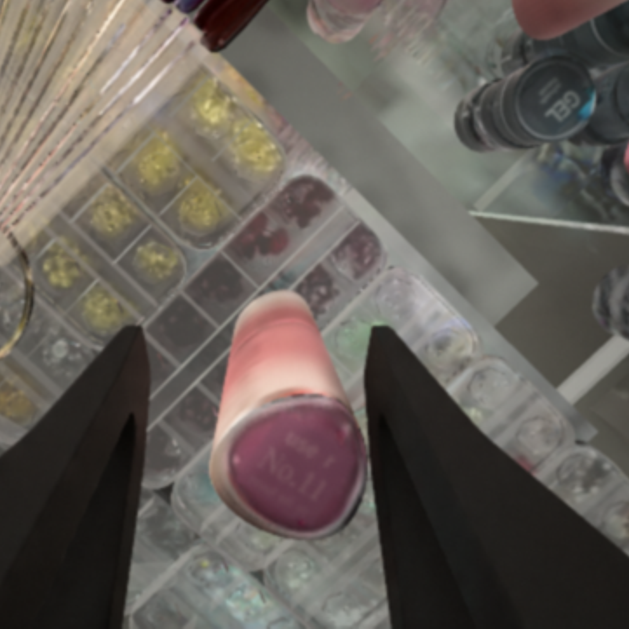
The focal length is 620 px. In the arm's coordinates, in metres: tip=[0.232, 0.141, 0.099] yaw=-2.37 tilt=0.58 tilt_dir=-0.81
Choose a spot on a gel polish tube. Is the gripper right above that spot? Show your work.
Gel polish tube: at (262, 309)
Going straight down, the gripper lands at: (258, 282)
Gap right in the picture ≈ 0.001 m
Gap up in the picture ≈ -0.004 m
Picture right, in the arm's axes = (cos(yaw), sin(yaw)) = (cos(-2.37), sin(-2.37)) = (-0.717, -0.697)
Picture up, in the arm's axes = (-sin(yaw), cos(yaw)) = (0.697, -0.717)
Move = gap right × picture right + gap up × picture up = 0.001 × (-0.717, -0.697) + (-0.004) × (0.697, -0.717) = (-0.004, 0.002) m
Goal = tip + move = (0.232, 0.141) + (-0.004, 0.002) = (0.228, 0.143) m
Length of the move = √((-0.004)² + 0.002²) = 0.004 m
Lined up (within 0.02 m)? 0.004 < 0.02, so yes
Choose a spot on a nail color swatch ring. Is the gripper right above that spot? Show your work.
Nail color swatch ring: at (20, 122)
Going straight down, the gripper lands at: (258, 282)
Gap right in the picture ≈ -0.068 m
Gap up in the picture ≈ 0.048 m
Picture right, in the arm's axes = (cos(yaw), sin(yaw)) = (cos(-2.37), sin(-2.37)) = (-0.717, -0.697)
Picture up, in the arm's axes = (-sin(yaw), cos(yaw)) = (0.697, -0.717)
Move = gap right × picture right + gap up × picture up = -0.068 × (-0.717, -0.697) + 0.048 × (0.697, -0.717) = (0.082, 0.013) m
Goal = tip + move = (0.232, 0.141) + (0.082, 0.013) = (0.314, 0.154) m
Length of the move = √(0.082² + 0.013²) = 0.083 m
Lined up (within 0.02 m)? 0.083 ≥ 0.02, so no
